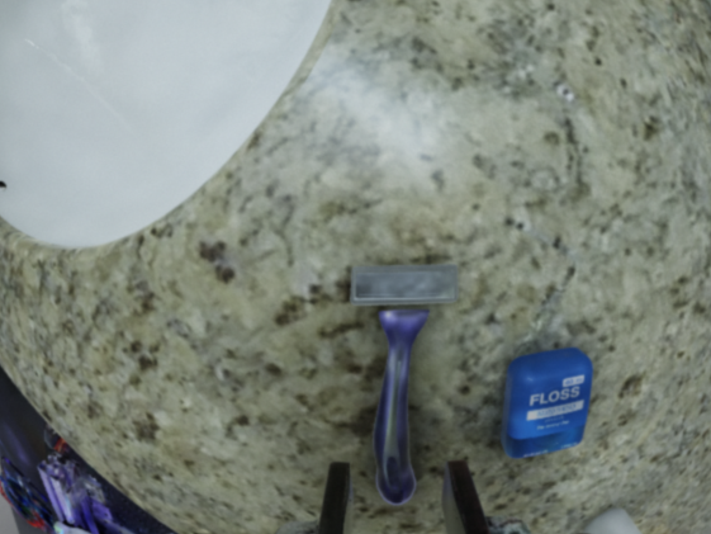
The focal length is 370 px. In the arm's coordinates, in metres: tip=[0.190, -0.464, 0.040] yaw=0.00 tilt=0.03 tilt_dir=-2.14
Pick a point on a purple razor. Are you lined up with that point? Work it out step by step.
Purple razor: pixel (394, 402)
Where the gripper would land: (396, 439)
Error right in the image ≈ -0.001 m
Error up in the image ≈ 0.020 m
Image right, in the arm's axes = (cos(yaw), sin(yaw)) = (cos(0.00), sin(0.00)) = (1.000, 0.000)
Image up, in the arm's axes = (-sin(yaw), cos(yaw)) = (0.000, 1.000)
Move = error right × image right + error up × image up = -0.001 × (1.000, 0.000) + 0.020 × (0.000, 1.000) = (-0.001, 0.020) m
New position = tip + move = (0.190, -0.464) + (-0.001, 0.020) = (0.189, -0.444) m
Length of the move = √((-0.001)² + 0.020²) = 0.02002 m
Lined up (within 0.02 m)? 0.02002 ≥ 0.02, so no
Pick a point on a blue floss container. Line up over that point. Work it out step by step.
Blue floss container: pixel (550, 388)
Where the gripper would land: (396, 439)
Error right in the image ≈ 0.065 m
Error up in the image ≈ 0.017 m
Image right, in the arm's axes = (cos(yaw), sin(yaw)) = (cos(0.00), sin(0.00)) = (1.000, 0.000)
Image up, in the arm's axes = (-sin(yaw), cos(yaw)) = (0.000, 1.000)
Move = error right × image right + error up × image up = 0.065 × (1.000, 0.000) + 0.017 × (0.000, 1.000) = (0.065, 0.017) m
New position = tip + move = (0.190, -0.464) + (0.065, 0.017) = (0.255, -0.447) m
Length of the move = √(0.065² + 0.017²) = 0.067 m
Lined up already (within 0.02 m)? 0.067 ≥ 0.02, so no
